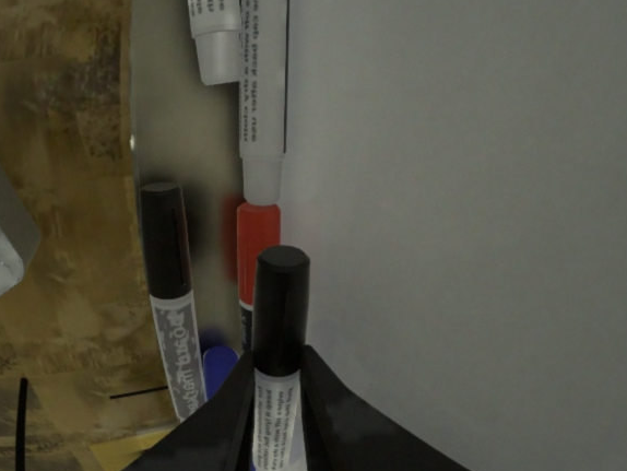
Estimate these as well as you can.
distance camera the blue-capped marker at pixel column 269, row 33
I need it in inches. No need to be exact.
4 inches
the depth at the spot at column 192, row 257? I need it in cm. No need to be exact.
13 centimeters
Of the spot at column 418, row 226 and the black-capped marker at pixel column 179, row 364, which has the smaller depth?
the spot at column 418, row 226
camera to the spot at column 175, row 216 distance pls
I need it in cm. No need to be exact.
11 centimeters
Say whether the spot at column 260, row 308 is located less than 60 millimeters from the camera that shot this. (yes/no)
no
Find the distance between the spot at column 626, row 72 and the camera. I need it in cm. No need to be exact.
3 centimeters
